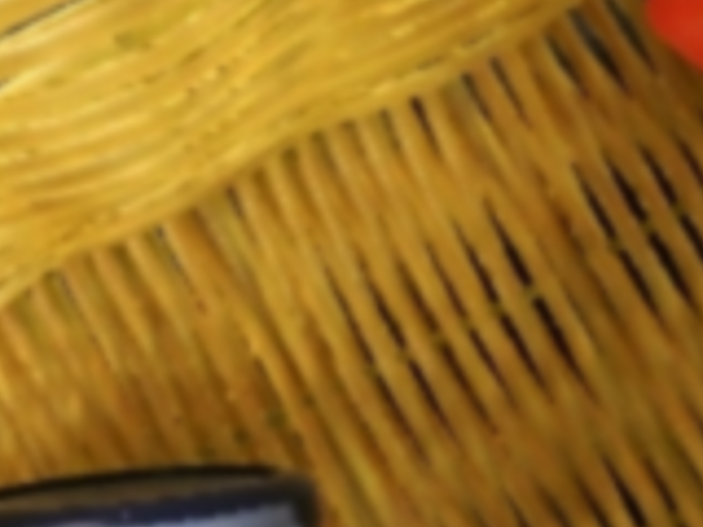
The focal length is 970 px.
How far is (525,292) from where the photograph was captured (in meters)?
0.150

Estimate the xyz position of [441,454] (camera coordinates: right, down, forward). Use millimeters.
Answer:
(13, 28, 143)

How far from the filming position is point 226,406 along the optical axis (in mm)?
140

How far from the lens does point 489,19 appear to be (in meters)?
0.142

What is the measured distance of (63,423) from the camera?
13.4 cm

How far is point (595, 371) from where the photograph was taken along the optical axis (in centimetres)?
14.9

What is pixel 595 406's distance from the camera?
0.150 m

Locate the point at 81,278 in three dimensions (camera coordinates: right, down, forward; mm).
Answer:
(-38, 2, 133)

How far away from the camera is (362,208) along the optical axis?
14.5cm

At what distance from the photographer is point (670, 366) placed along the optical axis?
0.153 m

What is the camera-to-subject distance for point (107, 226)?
0.129 m

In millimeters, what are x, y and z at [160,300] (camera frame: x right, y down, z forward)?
(-28, 6, 137)
